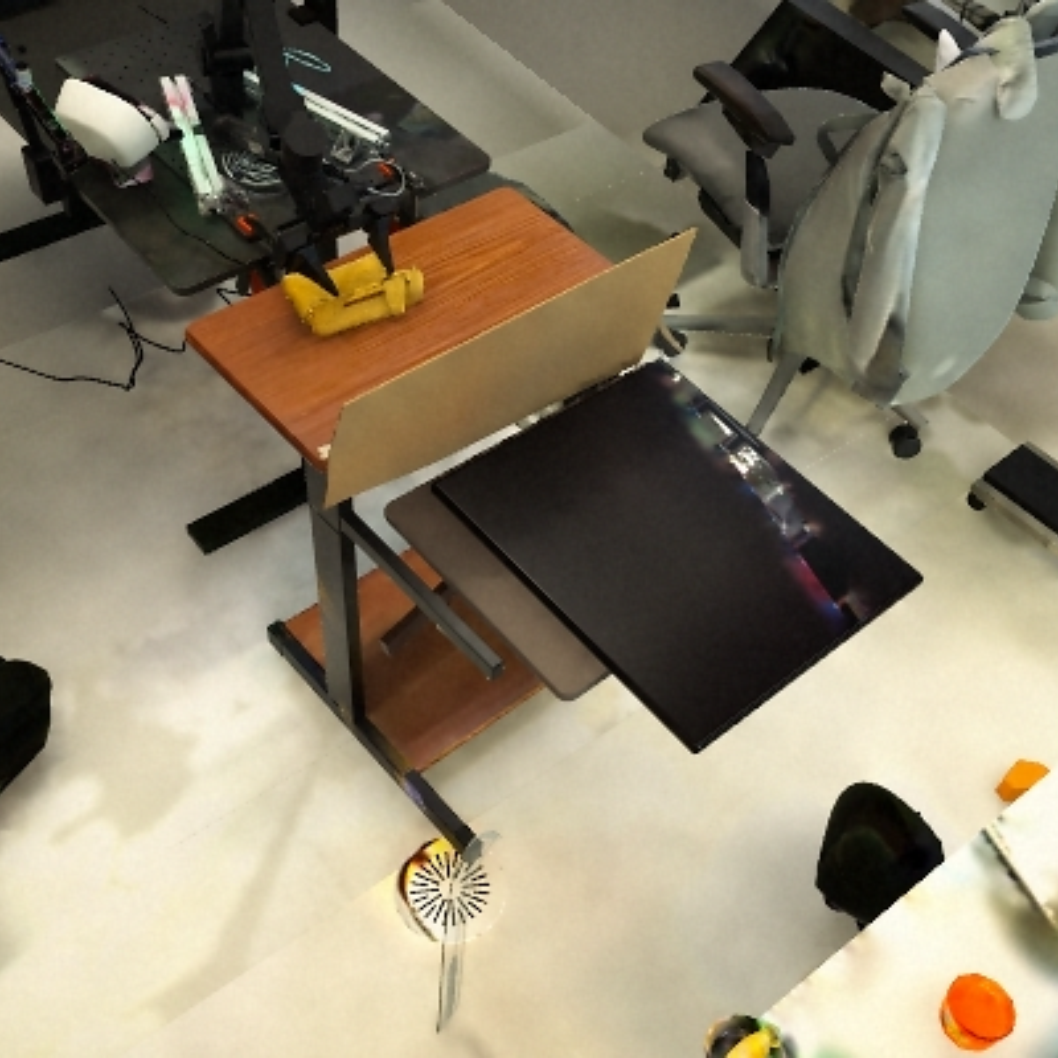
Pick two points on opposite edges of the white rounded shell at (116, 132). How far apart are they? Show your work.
True size ≈ 16.5 cm
Endpoints: (61, 91), (150, 158)
Size in pixels = sqrt((150 - 61)^2 + (158 - 91)^2) = 111 px
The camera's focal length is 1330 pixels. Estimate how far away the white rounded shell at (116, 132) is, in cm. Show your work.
Depth = focal length * true size / size in pixels = 1330 * 16.5 / 111 = 197.7 cm
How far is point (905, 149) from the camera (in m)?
2.11
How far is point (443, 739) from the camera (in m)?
2.27
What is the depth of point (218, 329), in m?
1.86
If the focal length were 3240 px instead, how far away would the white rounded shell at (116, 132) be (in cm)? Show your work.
Depth = focal length * true size / size in pixels = 3240 * 16.5 / 111 = 481.6 cm
